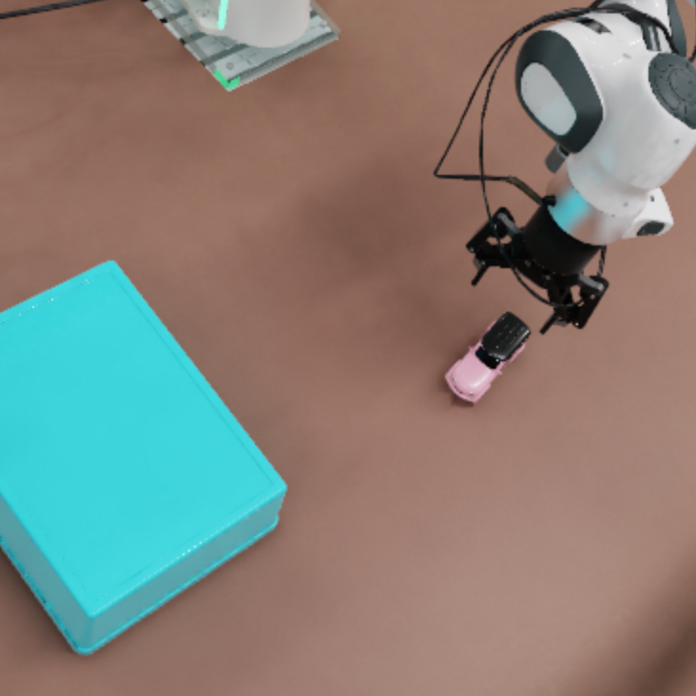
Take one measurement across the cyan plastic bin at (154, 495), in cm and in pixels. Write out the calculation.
Real size ≈ 32.6 cm
Opposite edges: (0, 313), (192, 584)
Size in pixels = √((192 − 0)² + (584 − 313)²) = 332 px
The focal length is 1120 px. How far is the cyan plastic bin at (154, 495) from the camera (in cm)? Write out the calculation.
Depth = focal length × real size ÷ size in pixels = 1120 × 32.6 ÷ 332 = 110.0 cm
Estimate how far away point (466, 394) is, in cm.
132.5
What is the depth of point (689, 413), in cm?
144.5
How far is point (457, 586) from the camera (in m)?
1.24
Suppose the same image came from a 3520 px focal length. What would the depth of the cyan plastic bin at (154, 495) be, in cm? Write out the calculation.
Depth = focal length × real size ÷ size in pixels = 3520 × 32.6 ÷ 332 = 345.6 cm
